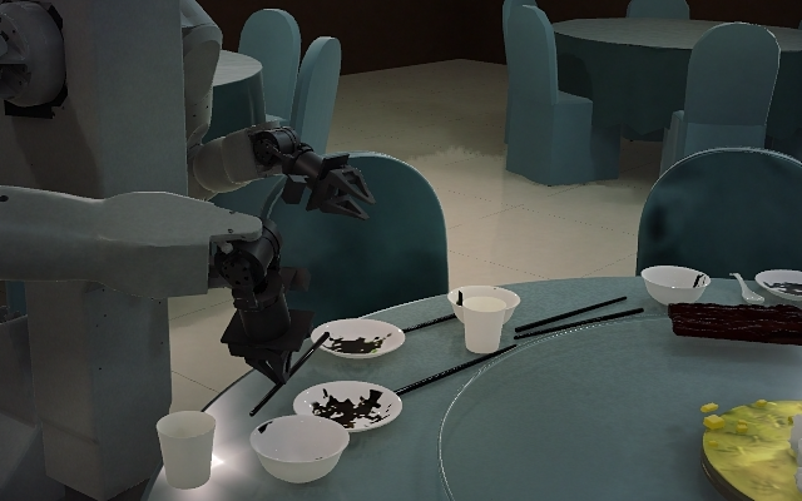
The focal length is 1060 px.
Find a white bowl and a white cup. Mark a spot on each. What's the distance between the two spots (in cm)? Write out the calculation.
White bowl: pixel (293, 452), depth ≈ 129.2 cm
White cup: pixel (181, 457), depth ≈ 120.2 cm
Difference across the image ≈ 11.9 cm
Depth difference = 129.2 − 120.2 = 9.0 cm
Total distance = √(difference across the image² + depth difference²) = √(11.9² + 9.0²) = 14.9 cm
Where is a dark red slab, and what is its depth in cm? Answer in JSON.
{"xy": [788, 326], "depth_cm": 162.5}
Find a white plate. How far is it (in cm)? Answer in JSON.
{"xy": [791, 289], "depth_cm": 191.3}
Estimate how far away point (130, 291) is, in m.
1.206
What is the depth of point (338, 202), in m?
1.788
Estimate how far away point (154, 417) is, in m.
1.887
